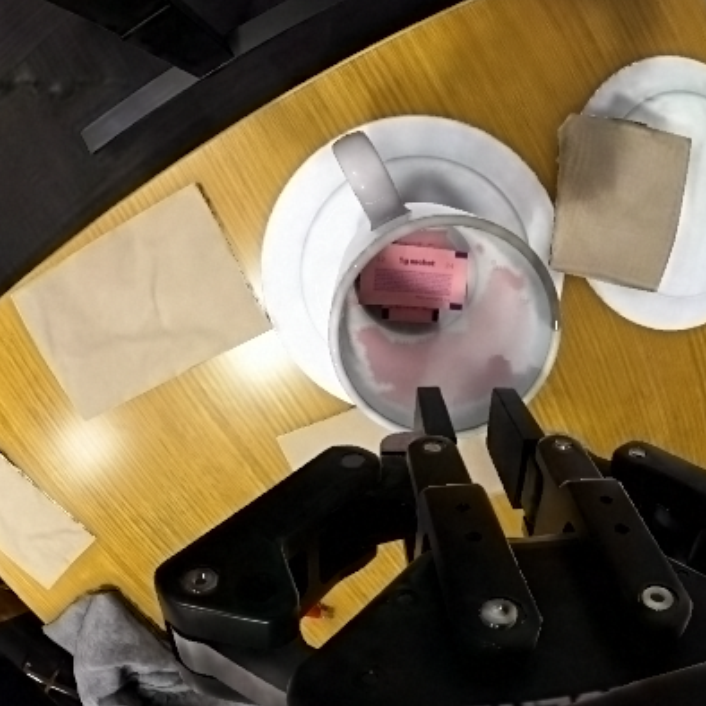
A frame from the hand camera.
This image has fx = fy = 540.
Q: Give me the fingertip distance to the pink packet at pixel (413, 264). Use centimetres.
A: roughly 14.6 cm
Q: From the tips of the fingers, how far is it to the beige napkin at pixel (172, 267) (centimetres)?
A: roughly 22.3 cm
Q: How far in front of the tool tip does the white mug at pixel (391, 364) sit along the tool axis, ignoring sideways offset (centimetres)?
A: roughly 9.7 cm
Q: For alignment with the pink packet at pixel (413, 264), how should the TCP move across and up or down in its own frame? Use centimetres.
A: 0.4 cm left and 2.2 cm up
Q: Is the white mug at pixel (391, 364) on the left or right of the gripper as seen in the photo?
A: left
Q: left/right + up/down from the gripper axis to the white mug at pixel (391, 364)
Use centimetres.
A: 1.8 cm left and 2.0 cm down
